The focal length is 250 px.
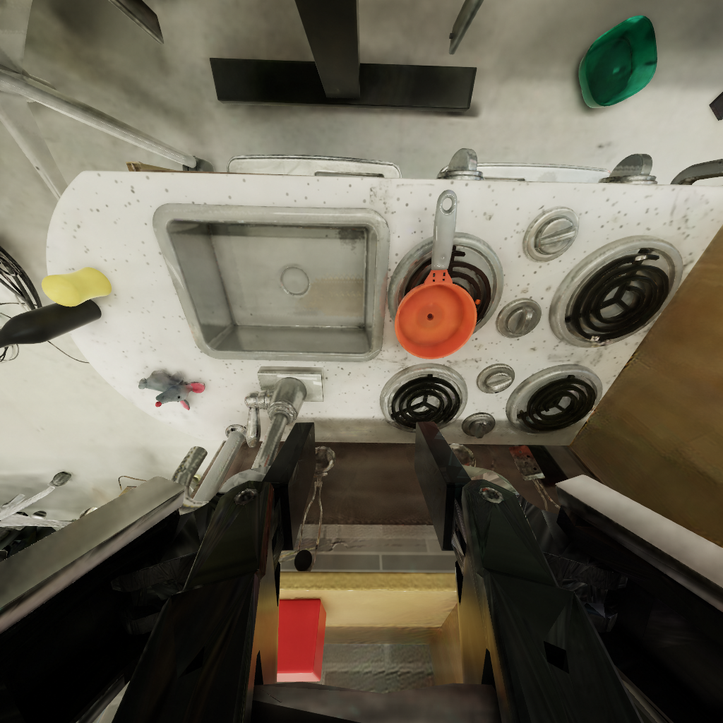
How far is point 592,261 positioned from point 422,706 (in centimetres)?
37.8

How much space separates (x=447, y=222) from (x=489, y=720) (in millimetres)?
257

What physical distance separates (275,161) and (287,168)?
0.017 m

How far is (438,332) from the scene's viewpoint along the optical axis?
304 millimetres

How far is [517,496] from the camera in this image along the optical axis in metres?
0.063

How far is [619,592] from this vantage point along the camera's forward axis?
49 mm

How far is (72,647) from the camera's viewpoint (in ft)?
0.141

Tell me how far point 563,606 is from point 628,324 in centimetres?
41.3

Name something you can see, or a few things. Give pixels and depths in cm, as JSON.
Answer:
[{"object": "orange pan", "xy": [431, 330], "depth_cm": 30.3}, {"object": "oven knob", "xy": [632, 167], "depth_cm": 27.3}, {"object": "green tub", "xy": [617, 70], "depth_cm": 58.6}, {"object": "black bottle", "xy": [73, 318], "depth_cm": 28.3}, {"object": "sink basin", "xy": [223, 288], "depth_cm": 36.4}]

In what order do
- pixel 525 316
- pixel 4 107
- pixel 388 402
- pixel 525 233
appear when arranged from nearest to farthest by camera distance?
pixel 525 233
pixel 525 316
pixel 388 402
pixel 4 107

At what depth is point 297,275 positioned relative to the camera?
357mm

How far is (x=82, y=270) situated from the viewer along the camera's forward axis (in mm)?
279

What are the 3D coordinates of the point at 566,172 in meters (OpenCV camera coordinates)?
(0.284, -0.261, 0.343)

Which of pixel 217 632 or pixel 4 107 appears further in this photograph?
pixel 4 107

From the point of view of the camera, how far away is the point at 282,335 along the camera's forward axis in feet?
1.240

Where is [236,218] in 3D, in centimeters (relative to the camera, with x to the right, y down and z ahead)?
(-13.0, -14.9, 25.8)

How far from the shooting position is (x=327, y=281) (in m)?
0.360

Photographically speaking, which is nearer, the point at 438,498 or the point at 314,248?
the point at 438,498
